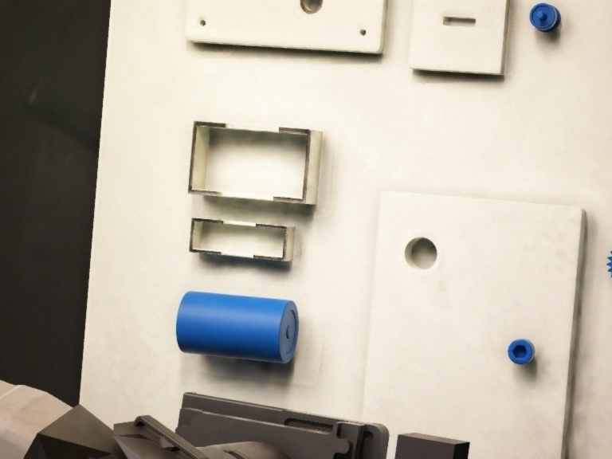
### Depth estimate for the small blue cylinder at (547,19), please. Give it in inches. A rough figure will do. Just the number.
38

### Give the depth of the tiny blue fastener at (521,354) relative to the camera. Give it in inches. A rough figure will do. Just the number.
38

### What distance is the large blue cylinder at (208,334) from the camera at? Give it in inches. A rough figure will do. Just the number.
39

